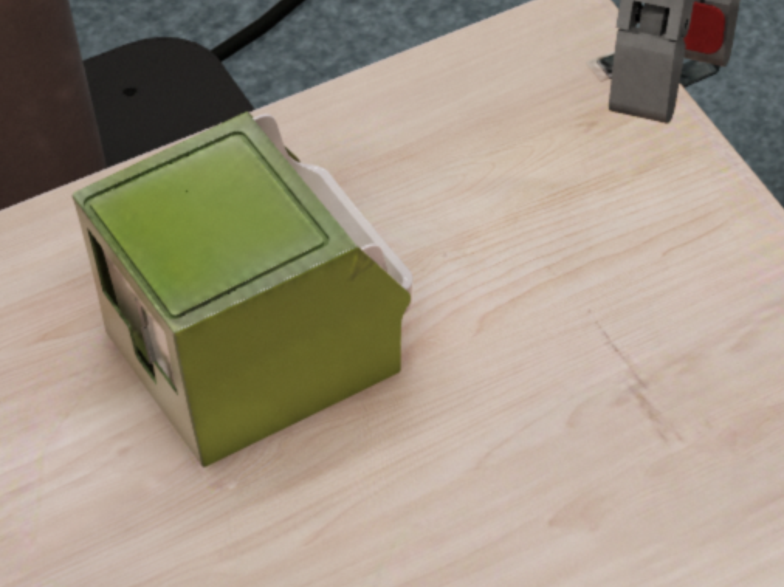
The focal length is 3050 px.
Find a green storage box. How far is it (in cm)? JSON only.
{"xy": [182, 245], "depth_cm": 181.6}
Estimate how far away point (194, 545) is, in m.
1.821
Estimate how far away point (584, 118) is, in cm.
205.8
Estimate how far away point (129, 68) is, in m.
2.635
